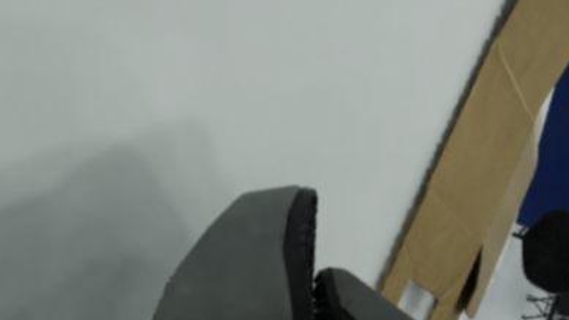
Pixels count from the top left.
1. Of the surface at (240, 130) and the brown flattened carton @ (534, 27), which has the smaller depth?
Should be the surface at (240, 130).
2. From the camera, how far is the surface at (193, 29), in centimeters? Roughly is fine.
The surface at (193, 29) sits about 9 centimeters away.
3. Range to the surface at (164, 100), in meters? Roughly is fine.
Depth: 0.09 meters.
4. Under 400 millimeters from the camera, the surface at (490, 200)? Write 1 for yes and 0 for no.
1
